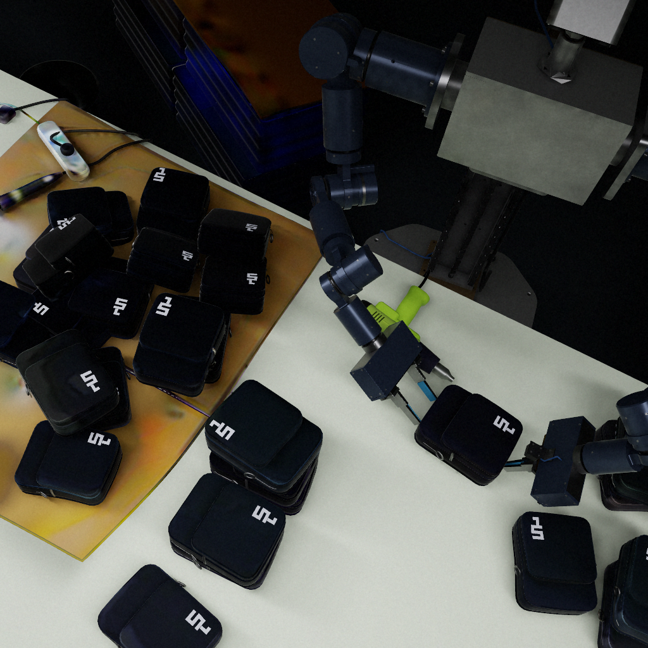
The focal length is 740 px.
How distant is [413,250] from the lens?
220.5 centimetres

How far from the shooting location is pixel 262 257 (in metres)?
1.590

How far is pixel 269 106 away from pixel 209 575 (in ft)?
4.930

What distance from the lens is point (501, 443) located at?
141.7 centimetres

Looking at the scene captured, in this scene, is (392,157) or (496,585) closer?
(496,585)

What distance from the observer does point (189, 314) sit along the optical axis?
1448mm

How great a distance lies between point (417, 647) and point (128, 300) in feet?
2.846

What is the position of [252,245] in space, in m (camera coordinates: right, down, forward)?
(-0.152, -0.165, 1.563)

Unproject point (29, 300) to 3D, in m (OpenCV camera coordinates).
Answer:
(-0.594, -0.047, 1.493)

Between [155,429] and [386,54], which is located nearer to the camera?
[386,54]

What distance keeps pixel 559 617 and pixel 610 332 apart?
1475 millimetres

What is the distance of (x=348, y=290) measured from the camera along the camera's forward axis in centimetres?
138.9

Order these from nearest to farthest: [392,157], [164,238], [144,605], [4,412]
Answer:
[144,605], [4,412], [164,238], [392,157]

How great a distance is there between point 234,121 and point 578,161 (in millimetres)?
1462

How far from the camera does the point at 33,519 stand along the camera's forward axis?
1346mm

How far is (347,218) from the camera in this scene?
2753 mm

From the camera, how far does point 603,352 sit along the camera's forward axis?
257.6 cm

